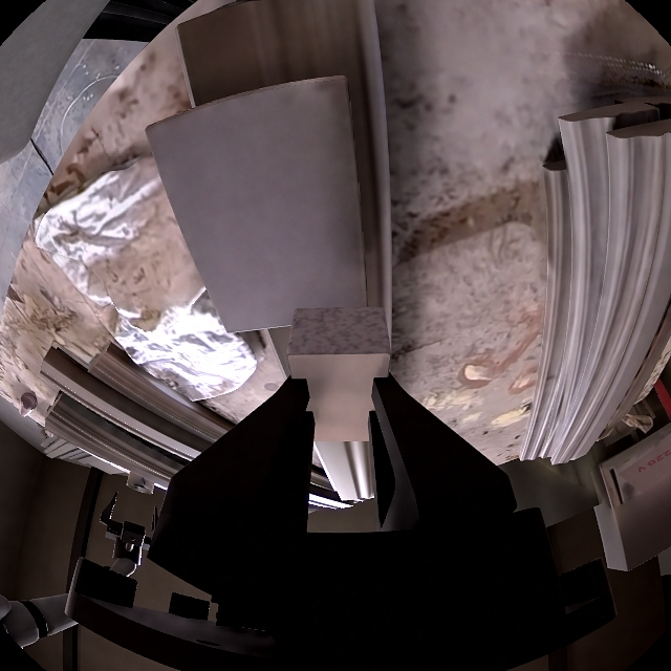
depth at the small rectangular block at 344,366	89 millimeters
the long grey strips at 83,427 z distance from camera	305 millimeters
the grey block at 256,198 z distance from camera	96 millimeters
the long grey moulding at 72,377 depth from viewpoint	239 millimeters
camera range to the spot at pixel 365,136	107 millimeters
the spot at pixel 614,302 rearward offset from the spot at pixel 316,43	86 millimeters
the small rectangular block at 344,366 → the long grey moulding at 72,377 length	322 millimeters
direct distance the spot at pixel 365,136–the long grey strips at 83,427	459 millimeters
